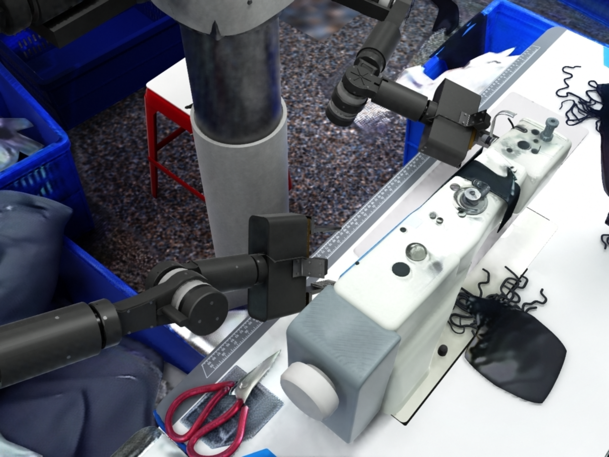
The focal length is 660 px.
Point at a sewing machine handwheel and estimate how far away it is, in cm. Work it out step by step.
Location: (308, 400)
Opposite edges: (288, 367), (333, 412)
Size in pixels = √((333 - 288)² + (412 - 367)²) = 64 px
Actual size ≈ 7.3 cm
Depth = focal length · actual size / size in pixels = 660 · 7.3 / 64 = 75.3 cm
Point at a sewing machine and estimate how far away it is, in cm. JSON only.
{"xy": [411, 290], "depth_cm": 79.9}
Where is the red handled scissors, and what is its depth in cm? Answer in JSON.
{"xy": [246, 383], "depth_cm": 95.7}
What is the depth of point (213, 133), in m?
1.159
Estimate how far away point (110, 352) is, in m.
1.561
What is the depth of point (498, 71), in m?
1.609
